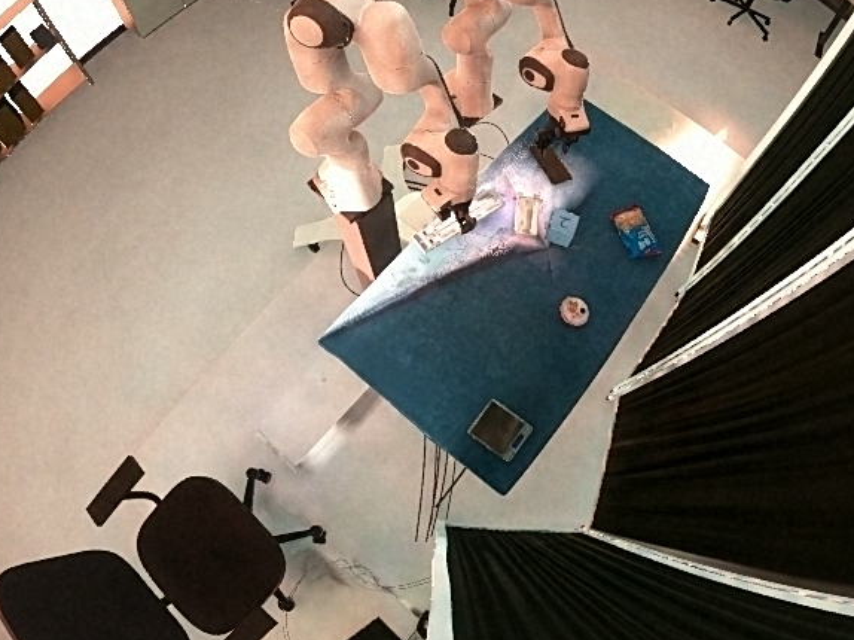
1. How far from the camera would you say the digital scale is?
approx. 107.4 cm
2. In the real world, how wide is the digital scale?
approx. 12.4 cm
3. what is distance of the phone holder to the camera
approx. 125.2 cm
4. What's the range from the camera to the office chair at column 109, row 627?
approx. 82.8 cm
